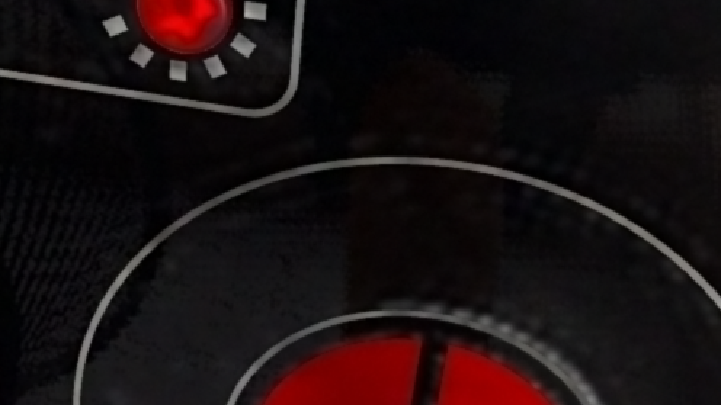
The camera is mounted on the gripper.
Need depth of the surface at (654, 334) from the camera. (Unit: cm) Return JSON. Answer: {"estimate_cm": 16.7}
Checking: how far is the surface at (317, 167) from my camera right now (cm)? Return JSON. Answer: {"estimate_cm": 16.2}
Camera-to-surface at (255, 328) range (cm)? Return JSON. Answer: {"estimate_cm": 17.6}
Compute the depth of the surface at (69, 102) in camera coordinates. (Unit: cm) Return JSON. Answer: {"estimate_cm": 16.2}
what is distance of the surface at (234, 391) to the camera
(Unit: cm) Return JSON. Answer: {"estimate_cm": 18.2}
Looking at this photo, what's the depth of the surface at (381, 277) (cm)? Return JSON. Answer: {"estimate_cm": 16.9}
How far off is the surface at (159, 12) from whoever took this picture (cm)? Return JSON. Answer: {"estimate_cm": 15.2}
